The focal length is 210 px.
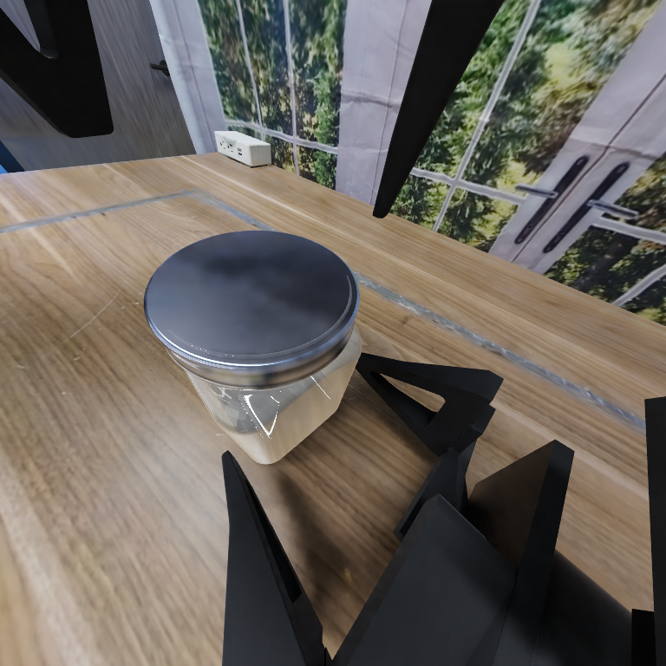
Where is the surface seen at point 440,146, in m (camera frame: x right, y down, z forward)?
(0.192, -0.335, 0.380)

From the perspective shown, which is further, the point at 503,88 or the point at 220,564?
the point at 503,88

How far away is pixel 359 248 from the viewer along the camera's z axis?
0.375 metres

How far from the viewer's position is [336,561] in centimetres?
13.2

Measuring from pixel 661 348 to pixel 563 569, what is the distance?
0.483 m

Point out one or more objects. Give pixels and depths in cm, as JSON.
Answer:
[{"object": "white box", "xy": [255, 153], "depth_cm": 55.1}]

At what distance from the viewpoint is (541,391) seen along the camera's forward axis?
233 mm

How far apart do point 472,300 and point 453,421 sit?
0.275 m

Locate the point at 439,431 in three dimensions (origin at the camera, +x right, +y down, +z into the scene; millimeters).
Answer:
(61, 57, 122)

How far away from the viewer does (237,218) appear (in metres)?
0.386

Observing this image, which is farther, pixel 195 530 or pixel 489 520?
pixel 195 530

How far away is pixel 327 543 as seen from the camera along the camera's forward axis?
5.36 inches

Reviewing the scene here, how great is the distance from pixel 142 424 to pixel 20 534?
2.75 inches

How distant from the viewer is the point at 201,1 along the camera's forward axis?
46.0 centimetres

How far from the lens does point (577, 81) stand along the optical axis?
27.1 cm

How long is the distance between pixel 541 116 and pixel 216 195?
1.813ft

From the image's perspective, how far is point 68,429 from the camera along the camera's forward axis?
6.13 inches

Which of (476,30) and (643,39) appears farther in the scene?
(643,39)
